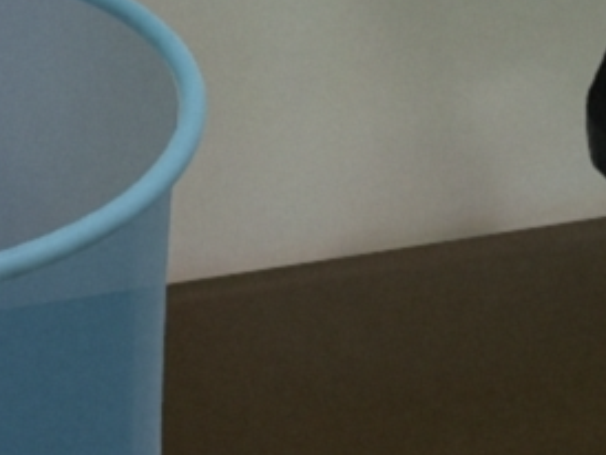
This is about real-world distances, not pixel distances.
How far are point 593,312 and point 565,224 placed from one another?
0.101 feet

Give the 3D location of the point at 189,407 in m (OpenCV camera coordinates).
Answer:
(-0.018, 0.029, 0.413)

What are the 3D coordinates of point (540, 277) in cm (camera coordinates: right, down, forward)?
(4.2, 0.9, 45.3)

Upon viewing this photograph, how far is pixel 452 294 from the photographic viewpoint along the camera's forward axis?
44.7cm

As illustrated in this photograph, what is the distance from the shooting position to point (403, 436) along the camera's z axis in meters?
0.41

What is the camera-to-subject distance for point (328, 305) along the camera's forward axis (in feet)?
1.45

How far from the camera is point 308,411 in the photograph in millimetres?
413

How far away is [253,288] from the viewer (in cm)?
44.6

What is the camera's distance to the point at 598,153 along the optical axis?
255 millimetres

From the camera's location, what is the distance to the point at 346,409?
0.41 m

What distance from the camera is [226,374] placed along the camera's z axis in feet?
1.39

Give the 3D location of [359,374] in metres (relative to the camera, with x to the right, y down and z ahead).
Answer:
(0.009, 0.024, 0.424)

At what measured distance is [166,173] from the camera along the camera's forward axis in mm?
279

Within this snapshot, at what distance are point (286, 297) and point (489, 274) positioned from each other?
37 millimetres

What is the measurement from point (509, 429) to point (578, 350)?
28mm

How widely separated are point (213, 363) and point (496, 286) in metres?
0.06
